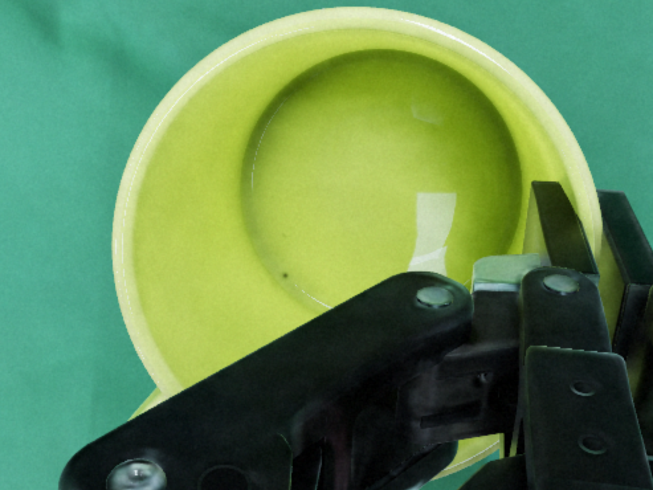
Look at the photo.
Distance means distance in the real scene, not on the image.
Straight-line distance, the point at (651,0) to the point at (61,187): 19.4 centimetres.
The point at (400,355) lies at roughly 10.8 centimetres from the camera.
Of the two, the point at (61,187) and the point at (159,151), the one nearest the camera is the point at (159,151).
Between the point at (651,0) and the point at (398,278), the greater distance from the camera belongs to the point at (651,0).
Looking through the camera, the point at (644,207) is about 26.1 centimetres away.
